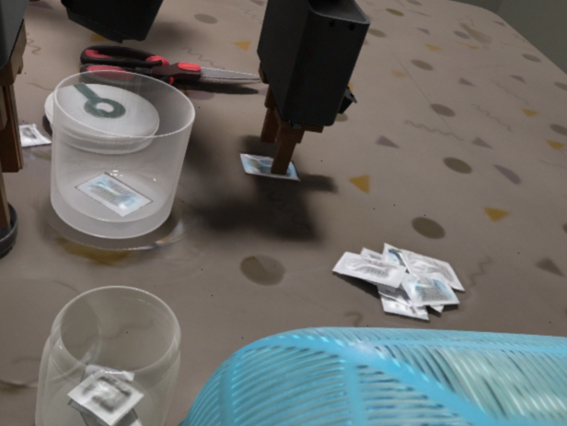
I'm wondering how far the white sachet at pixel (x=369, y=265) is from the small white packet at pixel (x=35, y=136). ~298 mm
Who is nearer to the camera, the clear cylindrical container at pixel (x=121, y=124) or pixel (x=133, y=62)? The clear cylindrical container at pixel (x=121, y=124)
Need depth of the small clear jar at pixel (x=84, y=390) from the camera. ~314 mm
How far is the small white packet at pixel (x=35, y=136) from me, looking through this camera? ~573 mm
